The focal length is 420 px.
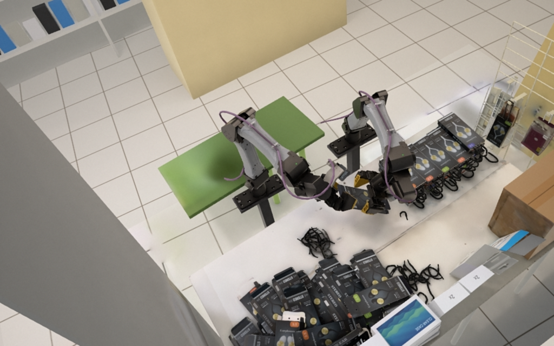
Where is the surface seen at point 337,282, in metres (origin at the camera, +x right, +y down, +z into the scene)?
(0.198, 0.359, 1.384)

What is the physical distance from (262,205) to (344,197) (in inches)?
19.15

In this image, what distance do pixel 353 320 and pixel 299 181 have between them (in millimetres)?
454

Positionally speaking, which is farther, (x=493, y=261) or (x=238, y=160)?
(x=238, y=160)

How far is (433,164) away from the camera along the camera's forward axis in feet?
5.03

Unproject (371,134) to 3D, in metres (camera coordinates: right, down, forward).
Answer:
(0.398, -0.163, 1.777)

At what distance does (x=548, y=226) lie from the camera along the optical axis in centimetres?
121.9

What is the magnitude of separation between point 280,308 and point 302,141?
2.992 feet

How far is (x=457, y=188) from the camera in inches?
61.03

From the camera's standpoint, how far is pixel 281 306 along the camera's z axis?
1360 mm

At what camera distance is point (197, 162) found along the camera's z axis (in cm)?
206.8

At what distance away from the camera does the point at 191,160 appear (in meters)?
2.08

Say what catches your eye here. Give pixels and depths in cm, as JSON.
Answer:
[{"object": "flat black box", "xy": [335, 317], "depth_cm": 131.5}]

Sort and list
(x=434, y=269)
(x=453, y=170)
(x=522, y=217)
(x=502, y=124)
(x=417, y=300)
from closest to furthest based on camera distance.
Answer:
(x=417, y=300) → (x=522, y=217) → (x=434, y=269) → (x=453, y=170) → (x=502, y=124)

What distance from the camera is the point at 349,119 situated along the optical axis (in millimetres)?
1630

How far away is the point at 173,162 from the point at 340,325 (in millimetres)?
1194

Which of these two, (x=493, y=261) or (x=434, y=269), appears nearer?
(x=493, y=261)

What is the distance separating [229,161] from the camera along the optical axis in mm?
2037
